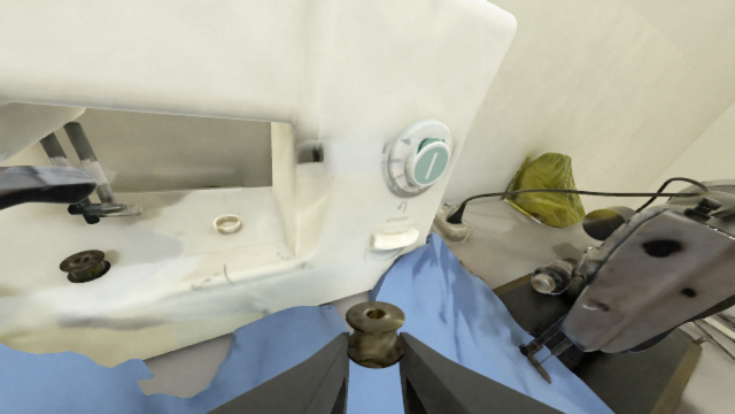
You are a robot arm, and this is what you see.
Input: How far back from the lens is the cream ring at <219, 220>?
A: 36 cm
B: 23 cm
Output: B
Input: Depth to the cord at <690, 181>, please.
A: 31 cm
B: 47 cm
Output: A
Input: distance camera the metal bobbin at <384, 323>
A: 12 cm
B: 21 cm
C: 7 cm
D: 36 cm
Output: C
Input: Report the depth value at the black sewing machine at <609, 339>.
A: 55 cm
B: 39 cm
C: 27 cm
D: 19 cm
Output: D
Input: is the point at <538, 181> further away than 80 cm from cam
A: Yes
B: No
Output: B
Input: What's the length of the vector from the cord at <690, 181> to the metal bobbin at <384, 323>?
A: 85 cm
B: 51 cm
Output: B
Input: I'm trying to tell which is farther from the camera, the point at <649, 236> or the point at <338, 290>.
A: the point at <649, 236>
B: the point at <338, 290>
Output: B
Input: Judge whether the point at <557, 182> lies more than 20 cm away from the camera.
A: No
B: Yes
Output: B
